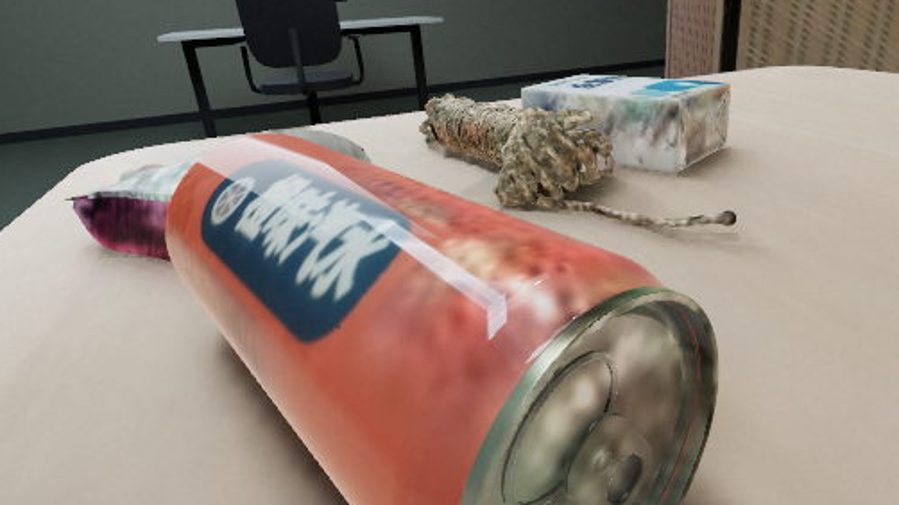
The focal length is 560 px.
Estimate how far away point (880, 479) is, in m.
0.109
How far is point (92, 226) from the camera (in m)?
0.235
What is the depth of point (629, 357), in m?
0.081
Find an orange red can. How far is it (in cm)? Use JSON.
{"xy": [545, 359], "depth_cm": 6.4}
